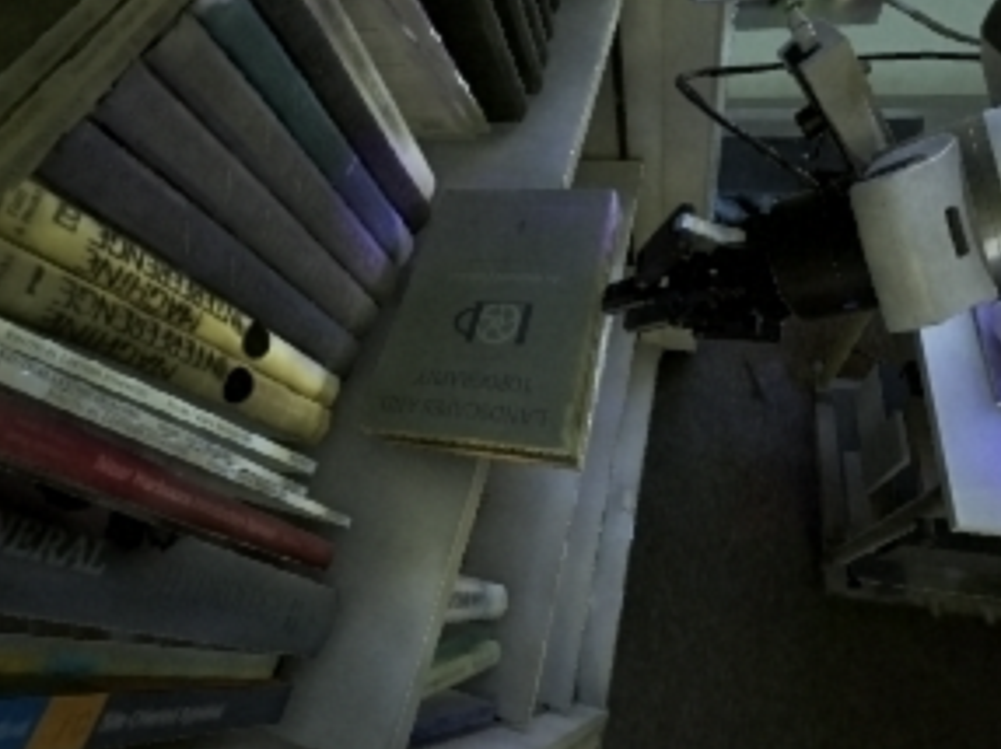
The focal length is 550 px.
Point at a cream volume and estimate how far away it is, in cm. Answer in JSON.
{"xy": [19, 225], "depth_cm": 23.4}
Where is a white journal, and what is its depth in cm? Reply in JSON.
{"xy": [159, 404], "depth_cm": 29.1}
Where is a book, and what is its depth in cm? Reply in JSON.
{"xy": [530, 316], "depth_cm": 41.5}
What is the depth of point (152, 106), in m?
0.282
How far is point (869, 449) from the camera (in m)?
1.313
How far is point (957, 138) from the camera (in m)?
0.241
